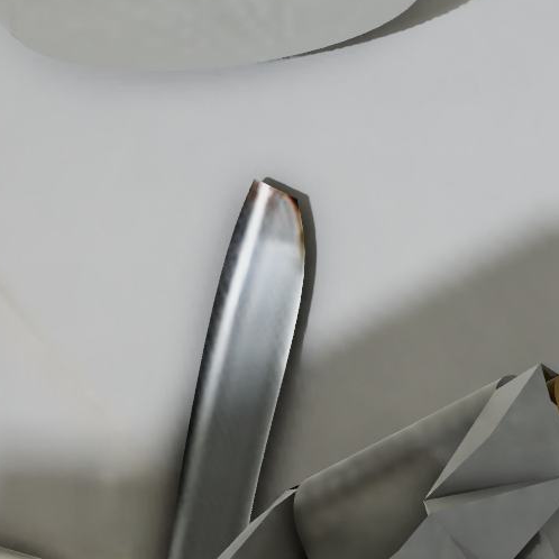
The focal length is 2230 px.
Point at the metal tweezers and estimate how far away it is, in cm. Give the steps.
Pixel: (259, 327)
Edge pixels: (199, 366), (281, 384)
Size in the image = √((281 − 199)² + (384 − 366)²) = 84 px
True size ≈ 1.3 cm
Depth = focal length × true size ÷ size in the image = 2230 × 1.3 ÷ 84 = 34.5 cm
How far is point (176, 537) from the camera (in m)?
0.330
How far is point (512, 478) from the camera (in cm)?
17.1
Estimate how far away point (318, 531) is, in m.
0.188
